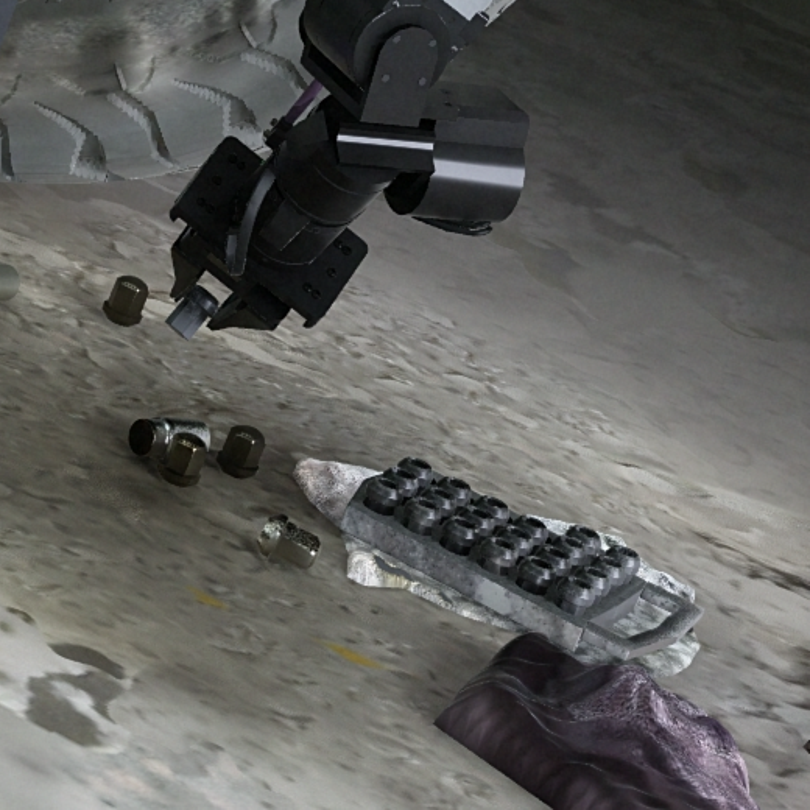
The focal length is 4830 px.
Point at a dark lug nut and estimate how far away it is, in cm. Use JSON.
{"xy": [122, 312], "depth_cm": 288.9}
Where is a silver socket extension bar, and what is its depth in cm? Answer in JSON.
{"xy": [2, 279], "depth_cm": 283.1}
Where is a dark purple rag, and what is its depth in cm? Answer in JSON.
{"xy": [589, 742], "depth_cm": 248.0}
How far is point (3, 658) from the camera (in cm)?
234.9
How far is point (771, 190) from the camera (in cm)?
383.0
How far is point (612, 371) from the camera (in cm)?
319.7
